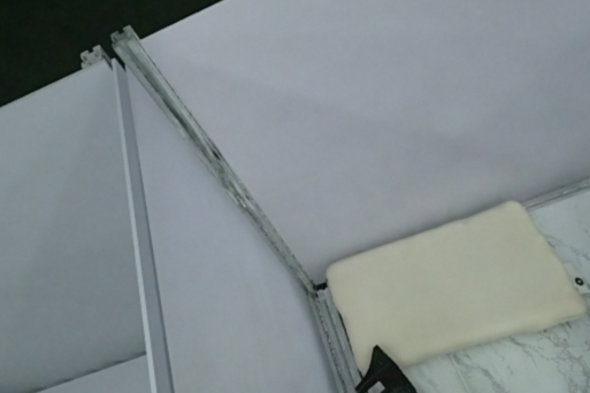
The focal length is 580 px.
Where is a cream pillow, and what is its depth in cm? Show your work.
Location: (466, 271)
Opposite edges: (346, 329), (556, 255)
Apparent span = √((556 − 346)² + (329 − 255)²) = 223 px
Physical span ≈ 47.8 cm
Depth = focal length × physical span / apparent span = 580 × 47.8 / 223 = 124.3 cm
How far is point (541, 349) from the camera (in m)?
1.235
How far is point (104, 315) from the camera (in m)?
1.384
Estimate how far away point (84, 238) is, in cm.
110.3
